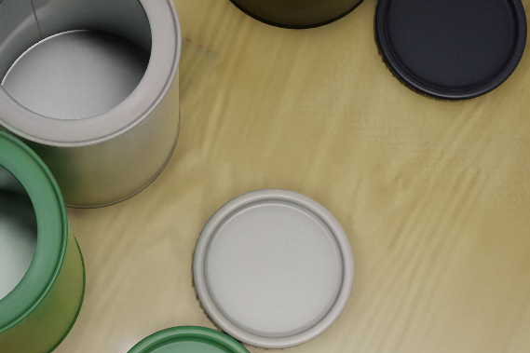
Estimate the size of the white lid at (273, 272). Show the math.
Real size ~ 8.8 cm
Edge pixels: (273, 188), (273, 349)
Size in pixels = 349 - 188 = 161 px
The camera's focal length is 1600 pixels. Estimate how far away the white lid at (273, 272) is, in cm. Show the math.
Depth = focal length * real size / size in pixels = 1600 * 8.8 / 161 = 87.5 cm
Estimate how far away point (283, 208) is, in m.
0.873
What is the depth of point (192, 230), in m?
0.870
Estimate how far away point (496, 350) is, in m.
0.870
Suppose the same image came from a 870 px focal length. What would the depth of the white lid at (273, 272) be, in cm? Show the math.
Depth = focal length * real size / size in pixels = 870 * 8.8 / 161 = 47.6 cm
